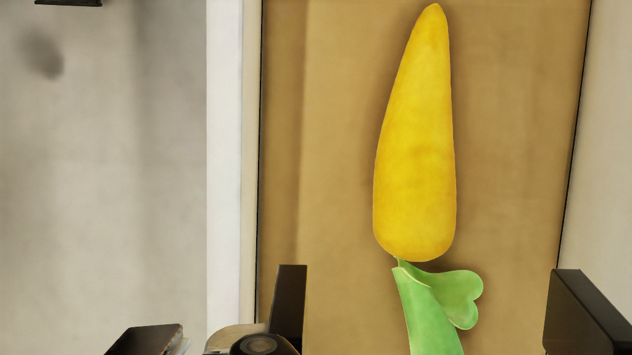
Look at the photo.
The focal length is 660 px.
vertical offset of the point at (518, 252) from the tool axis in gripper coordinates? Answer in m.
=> Move 0.053 m down.
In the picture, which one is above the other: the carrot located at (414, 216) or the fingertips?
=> In the picture, the carrot located at (414, 216) is above the fingertips.
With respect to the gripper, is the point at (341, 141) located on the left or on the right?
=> Left.
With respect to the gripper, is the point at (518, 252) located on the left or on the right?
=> Right.
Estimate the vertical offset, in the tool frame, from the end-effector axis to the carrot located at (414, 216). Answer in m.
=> Go 0.016 m down.
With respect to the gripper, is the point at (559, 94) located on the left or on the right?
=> Right.
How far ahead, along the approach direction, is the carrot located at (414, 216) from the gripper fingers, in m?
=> Something like 0.101 m.
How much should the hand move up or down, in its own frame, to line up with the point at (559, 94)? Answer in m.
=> Move 0.026 m up.
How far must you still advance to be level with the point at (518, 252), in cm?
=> Looks like 15.1 cm.
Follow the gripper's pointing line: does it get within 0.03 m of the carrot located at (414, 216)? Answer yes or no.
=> Yes.
